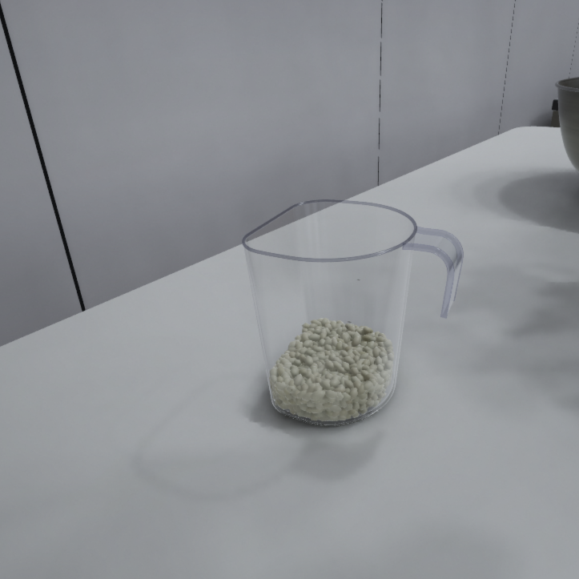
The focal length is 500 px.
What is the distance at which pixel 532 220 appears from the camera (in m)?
0.421

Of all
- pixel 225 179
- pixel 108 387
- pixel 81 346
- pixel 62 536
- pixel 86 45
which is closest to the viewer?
pixel 62 536

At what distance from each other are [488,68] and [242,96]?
53.8 cm

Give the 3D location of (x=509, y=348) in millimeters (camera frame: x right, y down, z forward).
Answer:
(112, 30, 253)

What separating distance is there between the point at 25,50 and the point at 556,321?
0.341 meters

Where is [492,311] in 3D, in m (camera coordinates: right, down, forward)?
(0.117, 0.013, 0.287)

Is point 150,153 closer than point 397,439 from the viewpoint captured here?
No

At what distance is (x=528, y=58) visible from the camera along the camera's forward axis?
0.906 metres

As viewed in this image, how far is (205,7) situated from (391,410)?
327 millimetres

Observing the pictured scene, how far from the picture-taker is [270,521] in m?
0.169

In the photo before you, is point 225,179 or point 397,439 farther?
point 225,179

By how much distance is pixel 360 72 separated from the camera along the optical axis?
541 mm

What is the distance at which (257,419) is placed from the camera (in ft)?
0.707

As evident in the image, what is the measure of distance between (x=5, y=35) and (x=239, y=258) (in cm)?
19.6

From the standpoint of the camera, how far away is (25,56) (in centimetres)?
29.5

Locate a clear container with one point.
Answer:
(319, 317)

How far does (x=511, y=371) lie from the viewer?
236 mm

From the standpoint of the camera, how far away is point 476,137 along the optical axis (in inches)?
32.19
